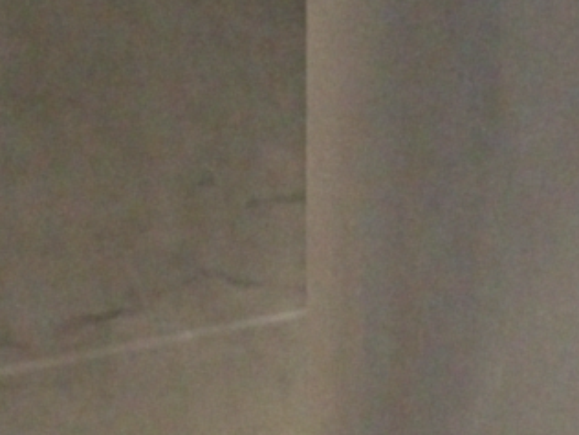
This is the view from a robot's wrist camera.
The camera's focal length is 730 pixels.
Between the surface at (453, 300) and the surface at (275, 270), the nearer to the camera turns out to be the surface at (453, 300).
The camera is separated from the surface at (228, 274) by 14 centimeters.
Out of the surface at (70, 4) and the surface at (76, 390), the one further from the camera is the surface at (76, 390).
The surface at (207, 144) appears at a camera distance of 13 centimeters.
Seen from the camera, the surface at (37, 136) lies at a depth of 12 centimeters.
